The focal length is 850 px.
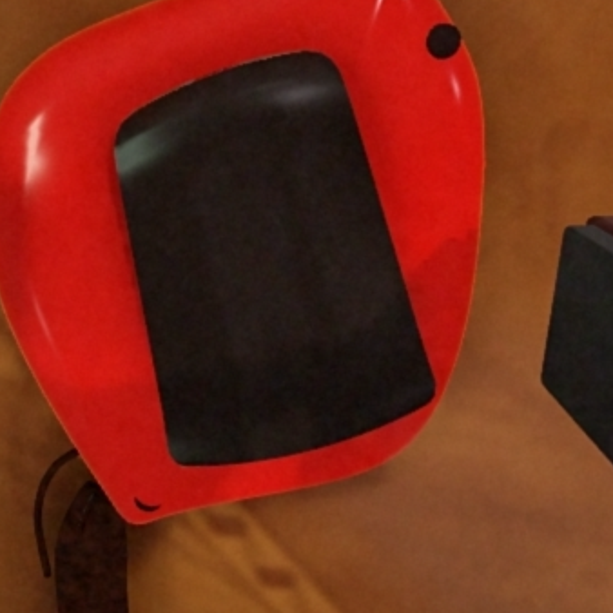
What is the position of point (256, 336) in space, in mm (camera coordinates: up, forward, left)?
(-4, 118, 7)

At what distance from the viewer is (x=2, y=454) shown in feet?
0.526

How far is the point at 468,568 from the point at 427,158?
0.101 m

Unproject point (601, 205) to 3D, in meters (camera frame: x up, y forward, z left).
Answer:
(0.018, 0.157, -0.051)

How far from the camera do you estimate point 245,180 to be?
4.20 inches

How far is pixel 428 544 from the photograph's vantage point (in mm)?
178

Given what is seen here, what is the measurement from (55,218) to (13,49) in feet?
0.135

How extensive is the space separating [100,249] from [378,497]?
8.6cm

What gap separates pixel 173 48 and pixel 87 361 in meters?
0.045

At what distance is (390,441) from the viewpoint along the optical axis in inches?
5.15

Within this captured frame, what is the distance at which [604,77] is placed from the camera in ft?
0.491

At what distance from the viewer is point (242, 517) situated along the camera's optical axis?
0.561ft

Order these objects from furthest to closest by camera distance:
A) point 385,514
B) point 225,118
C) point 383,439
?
1. point 385,514
2. point 383,439
3. point 225,118

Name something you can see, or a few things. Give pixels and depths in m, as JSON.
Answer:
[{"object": "red tape measure", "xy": [292, 98], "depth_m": 0.103}]

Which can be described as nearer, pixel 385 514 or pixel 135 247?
pixel 135 247

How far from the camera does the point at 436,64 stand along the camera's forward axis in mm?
113

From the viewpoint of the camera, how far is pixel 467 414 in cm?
16.8

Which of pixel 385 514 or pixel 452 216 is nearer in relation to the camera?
pixel 452 216
